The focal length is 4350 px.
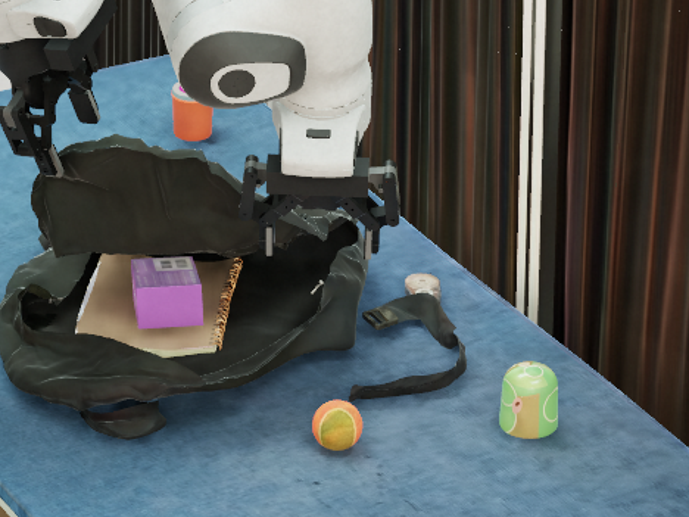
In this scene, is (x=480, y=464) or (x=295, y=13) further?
(x=480, y=464)

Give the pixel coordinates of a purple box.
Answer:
(162,282)

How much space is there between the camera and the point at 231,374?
409.2 cm

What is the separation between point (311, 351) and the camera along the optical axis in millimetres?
4193

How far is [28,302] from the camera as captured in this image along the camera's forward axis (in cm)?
429.5

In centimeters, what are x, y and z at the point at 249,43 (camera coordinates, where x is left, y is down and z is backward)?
(8.2, -18.5, -373.9)

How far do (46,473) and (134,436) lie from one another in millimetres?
99

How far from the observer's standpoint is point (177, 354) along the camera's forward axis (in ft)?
13.724

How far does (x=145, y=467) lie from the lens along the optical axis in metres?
4.039

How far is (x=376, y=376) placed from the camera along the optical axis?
4196mm

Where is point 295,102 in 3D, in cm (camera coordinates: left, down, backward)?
(4.3, -13.7, -381.4)

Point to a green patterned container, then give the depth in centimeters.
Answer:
[516, 421], 409.0 centimeters

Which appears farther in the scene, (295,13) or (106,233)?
(106,233)

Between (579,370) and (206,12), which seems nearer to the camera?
(206,12)

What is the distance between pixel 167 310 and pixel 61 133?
0.498 metres

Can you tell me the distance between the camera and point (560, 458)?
406.6 cm

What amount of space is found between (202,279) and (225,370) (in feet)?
0.733

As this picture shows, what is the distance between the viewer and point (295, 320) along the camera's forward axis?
4.272 m

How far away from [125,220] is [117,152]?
85 mm
